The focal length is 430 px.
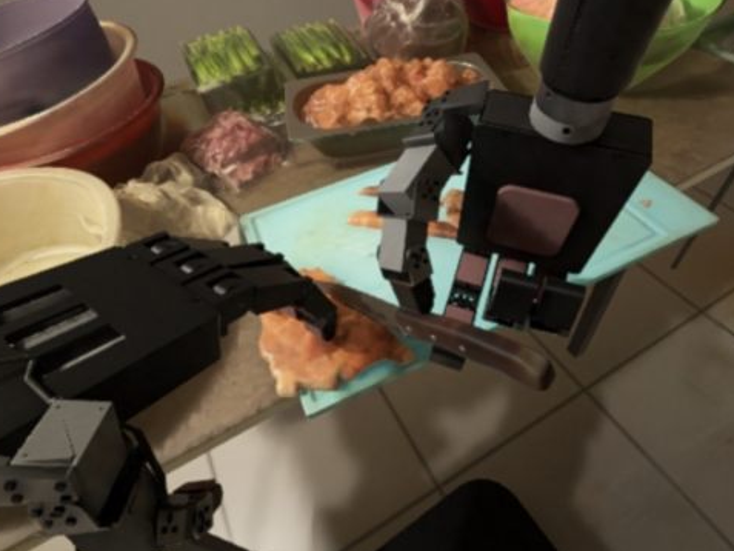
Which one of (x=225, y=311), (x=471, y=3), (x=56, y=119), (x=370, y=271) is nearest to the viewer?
(x=225, y=311)

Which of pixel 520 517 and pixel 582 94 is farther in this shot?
pixel 520 517

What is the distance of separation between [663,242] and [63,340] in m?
0.556

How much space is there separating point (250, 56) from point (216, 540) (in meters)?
0.978

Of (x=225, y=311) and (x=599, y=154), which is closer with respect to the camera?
(x=599, y=154)

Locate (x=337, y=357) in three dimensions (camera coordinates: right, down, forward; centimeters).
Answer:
(-2.6, 7.8, 41.9)

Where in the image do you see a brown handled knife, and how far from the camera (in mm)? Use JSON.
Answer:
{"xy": [505, 359], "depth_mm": 243}

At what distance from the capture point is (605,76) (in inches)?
8.07

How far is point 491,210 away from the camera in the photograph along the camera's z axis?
1.054 ft

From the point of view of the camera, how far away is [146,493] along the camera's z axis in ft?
0.726

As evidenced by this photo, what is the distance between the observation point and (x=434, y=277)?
486 millimetres

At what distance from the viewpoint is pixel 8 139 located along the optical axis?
1.819ft

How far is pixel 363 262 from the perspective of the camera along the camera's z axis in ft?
1.690

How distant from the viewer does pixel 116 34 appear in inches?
26.93

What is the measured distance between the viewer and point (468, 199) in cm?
32.1

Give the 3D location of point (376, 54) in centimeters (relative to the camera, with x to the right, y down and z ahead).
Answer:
(1.8, -37.7, 72.0)

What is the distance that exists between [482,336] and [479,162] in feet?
0.387

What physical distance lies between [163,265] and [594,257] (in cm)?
43.2
